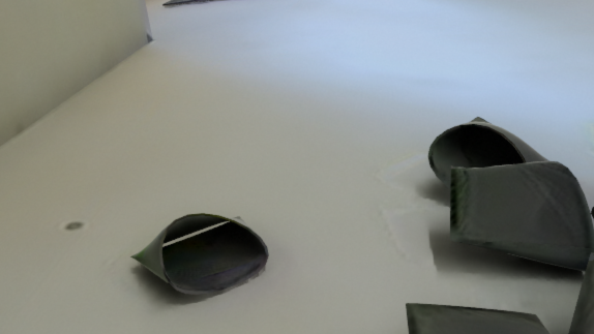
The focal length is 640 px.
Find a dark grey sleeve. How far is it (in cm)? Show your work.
Pixel: (227, 262)
Opposite edges: (174, 221), (229, 287)
Apparent size = √((229 − 174)² + (287 − 221)²) = 86 px
Physical size ≈ 2.8 cm
Depth = focal length × physical size / apparent size = 640 × 2.8 / 86 = 20.8 cm
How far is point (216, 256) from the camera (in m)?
0.218
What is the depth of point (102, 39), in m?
0.544
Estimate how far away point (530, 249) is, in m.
0.180
